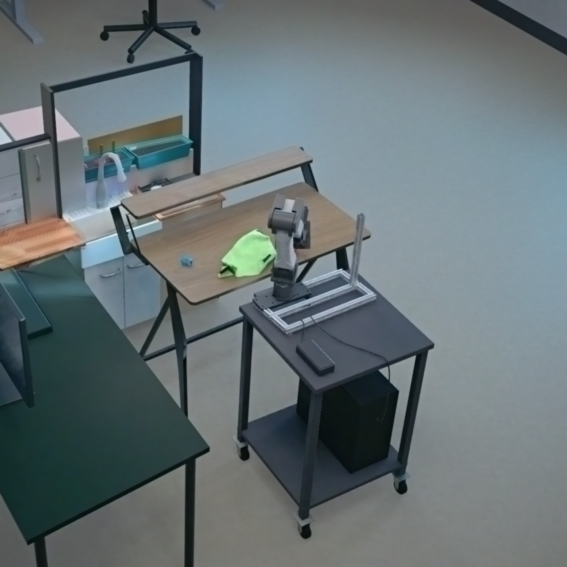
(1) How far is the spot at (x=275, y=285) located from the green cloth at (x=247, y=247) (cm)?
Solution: 33cm
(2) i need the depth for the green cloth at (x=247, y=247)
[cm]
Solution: 387cm
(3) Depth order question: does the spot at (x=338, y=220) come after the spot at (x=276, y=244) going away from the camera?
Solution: yes
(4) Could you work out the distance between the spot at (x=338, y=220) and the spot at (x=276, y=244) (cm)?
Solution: 67cm
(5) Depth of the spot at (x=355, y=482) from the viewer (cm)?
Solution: 377cm
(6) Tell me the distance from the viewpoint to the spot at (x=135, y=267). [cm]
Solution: 432cm
